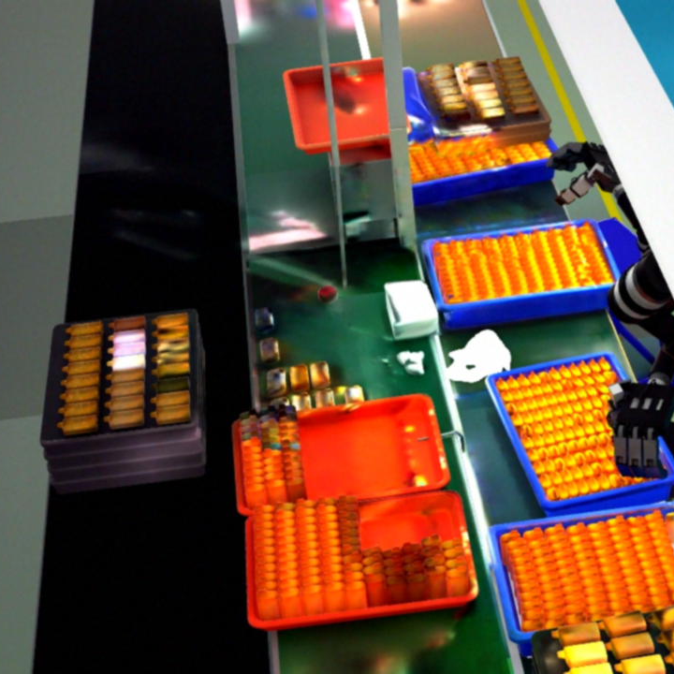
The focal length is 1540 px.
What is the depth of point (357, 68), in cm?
436.0
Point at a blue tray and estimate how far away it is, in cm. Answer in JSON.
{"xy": [482, 315], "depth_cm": 384.6}
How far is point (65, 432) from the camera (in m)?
3.33
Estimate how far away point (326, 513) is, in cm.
313.3
